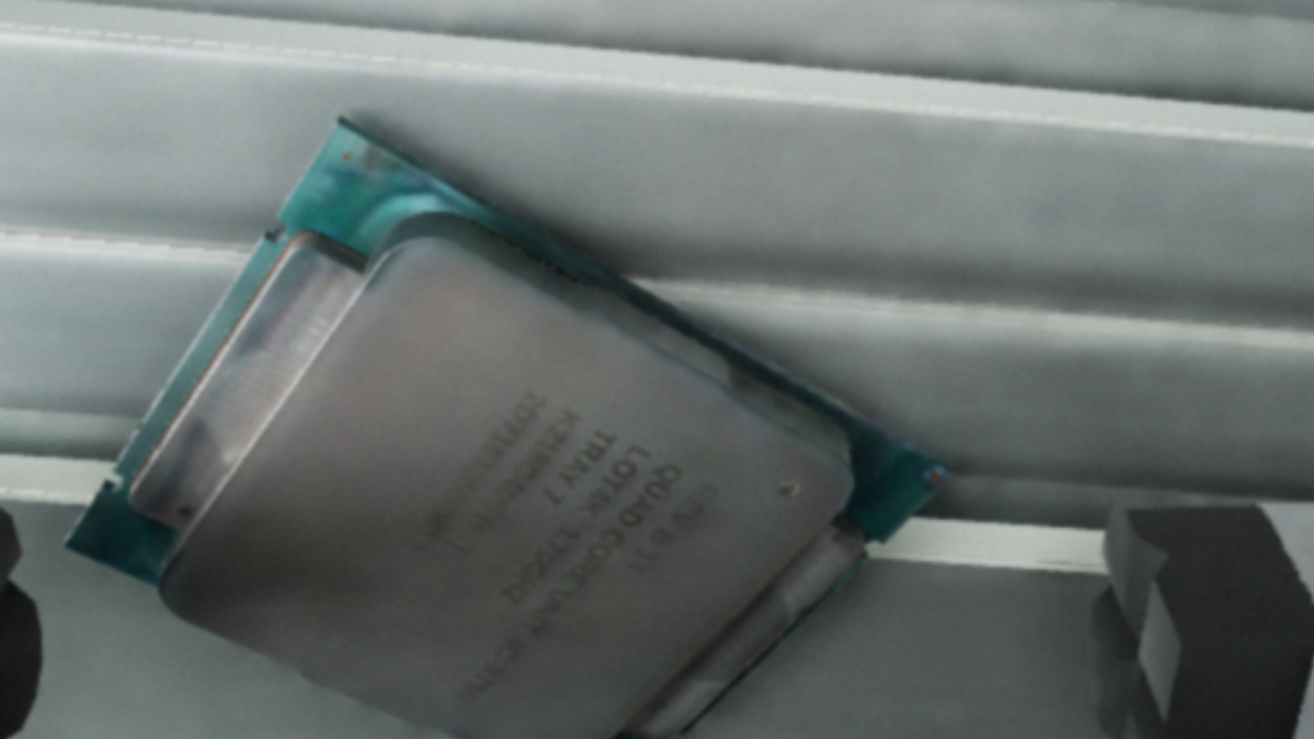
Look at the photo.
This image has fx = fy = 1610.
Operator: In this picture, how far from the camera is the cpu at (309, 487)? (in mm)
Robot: 117
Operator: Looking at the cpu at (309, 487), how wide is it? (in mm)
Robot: 51
